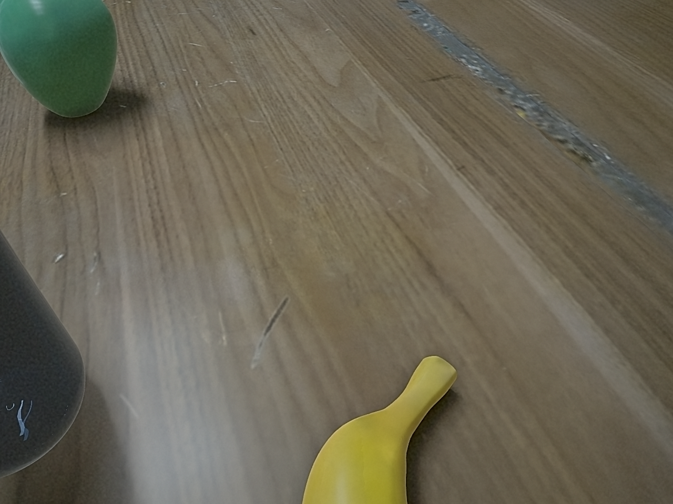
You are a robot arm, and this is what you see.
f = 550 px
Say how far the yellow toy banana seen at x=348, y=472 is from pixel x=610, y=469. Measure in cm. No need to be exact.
9 centimeters
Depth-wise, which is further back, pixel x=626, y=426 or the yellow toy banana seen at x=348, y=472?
Pixel x=626, y=426
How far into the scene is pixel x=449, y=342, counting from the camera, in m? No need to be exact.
0.23 meters
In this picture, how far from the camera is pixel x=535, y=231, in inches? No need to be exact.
11 inches
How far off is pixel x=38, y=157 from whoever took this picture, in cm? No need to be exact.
34 centimeters
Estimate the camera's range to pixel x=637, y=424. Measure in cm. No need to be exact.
20 centimeters
